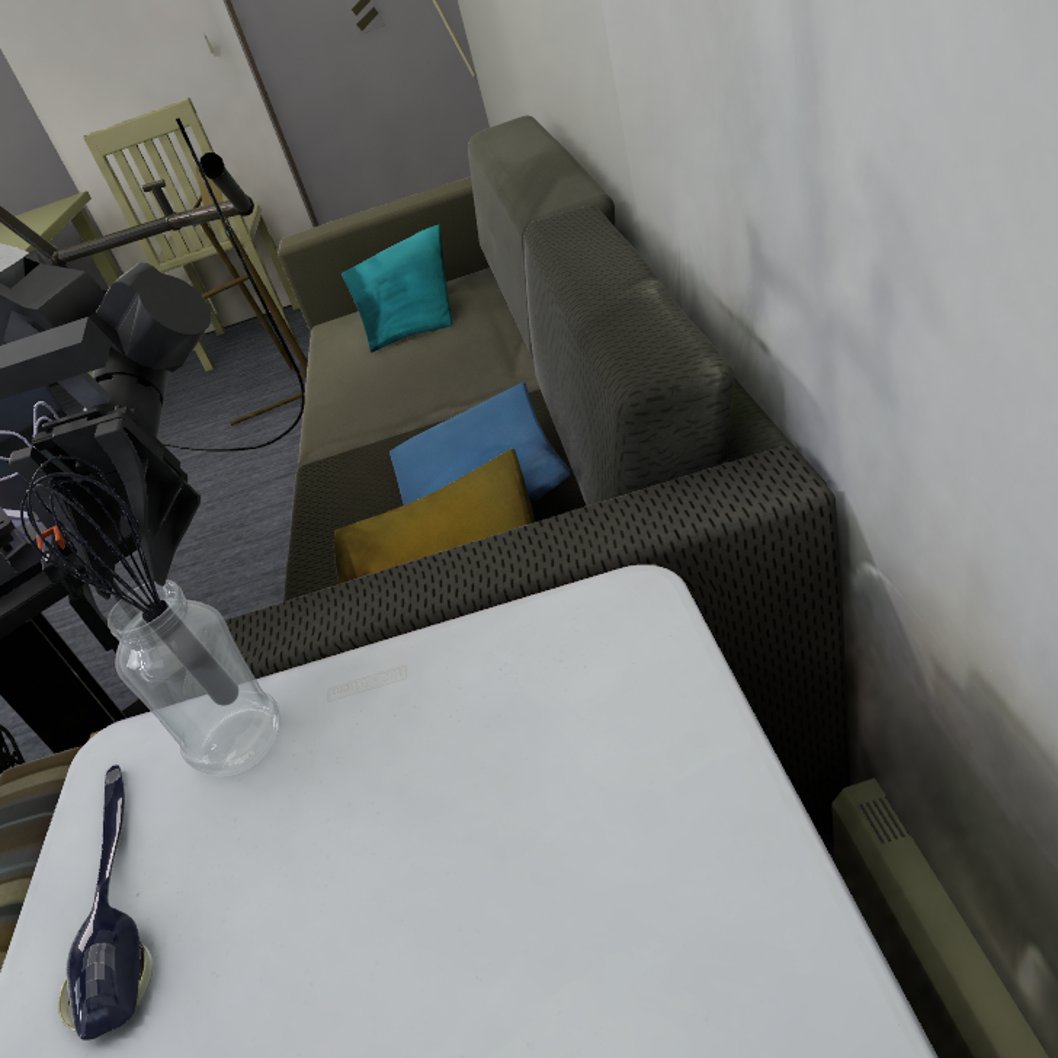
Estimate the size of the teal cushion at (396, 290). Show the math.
Actual span ≈ 22.3 cm
Opposite edges: (356, 304), (445, 275)
Span in the image = √((445 - 356)² + (304 - 275)²) = 94 px
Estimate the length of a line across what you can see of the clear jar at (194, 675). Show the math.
Actual span ≈ 8.4 cm
Opposite edges: (151, 710), (236, 643)
Span in the image = √((236 - 151)² + (710 - 643)²) = 108 px
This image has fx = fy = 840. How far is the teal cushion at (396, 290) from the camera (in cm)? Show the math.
Distance = focal length × actual span / span in the image = 840 × 22.3 / 94 = 199.3 cm
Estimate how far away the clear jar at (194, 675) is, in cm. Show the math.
Distance = focal length × actual span / span in the image = 840 × 8.4 / 108 = 65.3 cm
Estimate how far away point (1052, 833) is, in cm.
65.5
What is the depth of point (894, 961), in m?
1.01
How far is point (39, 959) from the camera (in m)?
0.64
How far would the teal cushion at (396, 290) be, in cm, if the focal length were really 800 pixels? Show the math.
Distance = focal length × actual span / span in the image = 800 × 22.3 / 94 = 189.8 cm
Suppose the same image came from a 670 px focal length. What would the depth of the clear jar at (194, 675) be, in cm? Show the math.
Distance = focal length × actual span / span in the image = 670 × 8.4 / 108 = 52.1 cm
